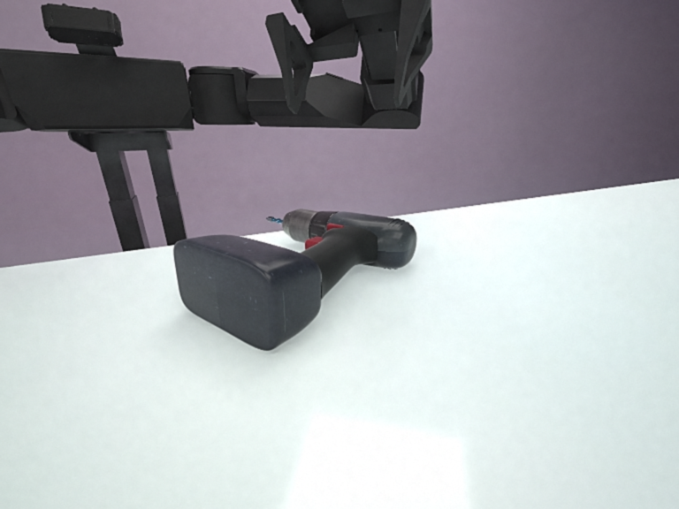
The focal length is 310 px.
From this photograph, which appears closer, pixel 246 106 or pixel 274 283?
pixel 274 283

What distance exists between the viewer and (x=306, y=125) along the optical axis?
64.0 centimetres

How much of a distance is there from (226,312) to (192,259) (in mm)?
45

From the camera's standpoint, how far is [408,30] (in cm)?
24.4

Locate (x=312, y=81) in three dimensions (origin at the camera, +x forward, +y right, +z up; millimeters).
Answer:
(586, -52, 330)

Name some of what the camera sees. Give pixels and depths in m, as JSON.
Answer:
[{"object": "dark cordless drill", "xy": [236, 296], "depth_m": 0.195}]

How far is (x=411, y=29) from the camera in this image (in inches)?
9.56

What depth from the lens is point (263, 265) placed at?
17.9cm

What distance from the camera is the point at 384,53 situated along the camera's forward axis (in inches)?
16.31

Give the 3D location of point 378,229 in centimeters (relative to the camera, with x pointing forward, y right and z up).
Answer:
(30.2, 3.9, 2.5)

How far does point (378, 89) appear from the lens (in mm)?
490

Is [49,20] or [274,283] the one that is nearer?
[274,283]

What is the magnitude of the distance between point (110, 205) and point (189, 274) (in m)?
0.63

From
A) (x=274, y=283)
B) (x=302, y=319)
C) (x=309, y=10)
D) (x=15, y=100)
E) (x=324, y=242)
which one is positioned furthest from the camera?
(x=15, y=100)

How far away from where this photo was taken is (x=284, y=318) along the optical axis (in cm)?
18.7

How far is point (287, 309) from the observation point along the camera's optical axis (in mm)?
188

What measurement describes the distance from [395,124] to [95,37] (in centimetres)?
50.7

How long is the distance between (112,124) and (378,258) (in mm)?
564
